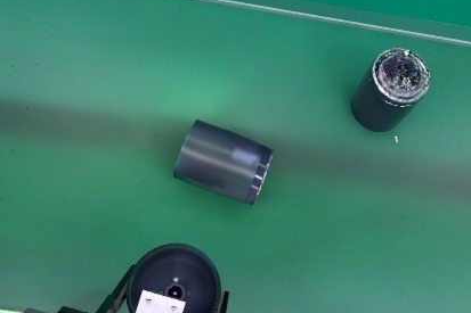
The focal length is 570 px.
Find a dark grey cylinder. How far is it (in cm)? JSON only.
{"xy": [228, 167], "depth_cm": 58.7}
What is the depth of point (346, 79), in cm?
71.3
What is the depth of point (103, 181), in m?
0.634
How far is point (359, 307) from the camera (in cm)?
62.3
